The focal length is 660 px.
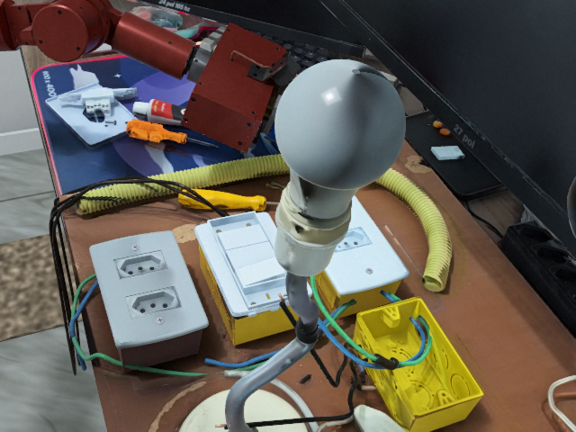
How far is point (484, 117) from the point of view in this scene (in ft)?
1.782

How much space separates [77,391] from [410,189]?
96.1 centimetres

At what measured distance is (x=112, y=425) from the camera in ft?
1.773

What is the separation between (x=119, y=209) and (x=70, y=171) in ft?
0.343

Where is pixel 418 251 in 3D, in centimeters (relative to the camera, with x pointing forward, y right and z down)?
(72.2, 14.2, 3.9)

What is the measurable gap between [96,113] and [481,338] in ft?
1.788

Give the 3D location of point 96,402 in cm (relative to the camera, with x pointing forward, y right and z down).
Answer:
(139.0, -40.3, 39.3)

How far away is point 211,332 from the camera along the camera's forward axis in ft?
2.019

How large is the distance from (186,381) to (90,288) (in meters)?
0.136

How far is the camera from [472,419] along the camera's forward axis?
0.577 m

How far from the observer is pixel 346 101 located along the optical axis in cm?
28.5

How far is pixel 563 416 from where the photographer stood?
1.824ft

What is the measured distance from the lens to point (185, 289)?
1.909 feet

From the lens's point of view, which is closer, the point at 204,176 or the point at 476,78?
the point at 476,78

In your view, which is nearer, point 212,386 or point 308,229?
point 308,229

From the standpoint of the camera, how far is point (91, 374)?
1436 mm
